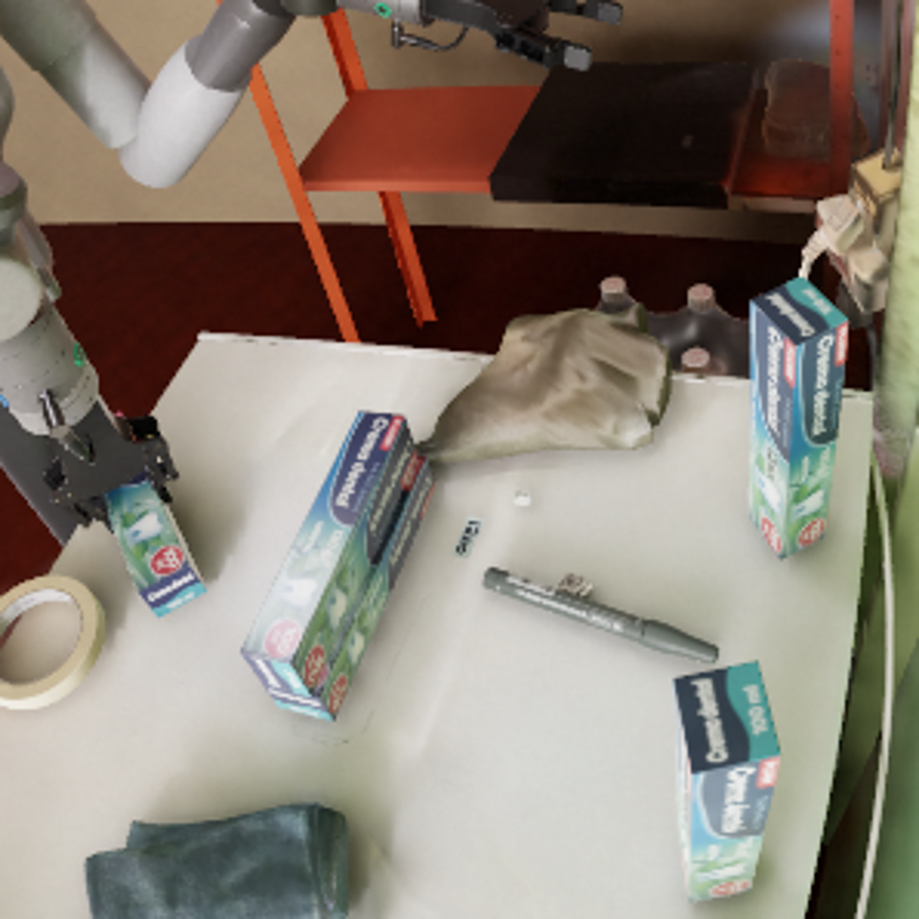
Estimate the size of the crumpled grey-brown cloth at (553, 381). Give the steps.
Actual span ≈ 14.4 cm
Opposite edges: (462, 389), (671, 373)
Apparent span = √((671 - 462)² + (389 - 373)²) = 210 px
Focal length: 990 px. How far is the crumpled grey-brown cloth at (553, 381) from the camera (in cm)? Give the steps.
Depth = focal length · actual span / apparent span = 990 · 14.4 / 210 = 67.9 cm
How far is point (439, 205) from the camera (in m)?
2.414
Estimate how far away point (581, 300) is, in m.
2.127
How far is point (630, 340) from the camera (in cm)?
64.3
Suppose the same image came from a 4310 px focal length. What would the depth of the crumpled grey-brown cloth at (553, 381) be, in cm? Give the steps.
Depth = focal length · actual span / apparent span = 4310 · 14.4 / 210 = 295.5 cm
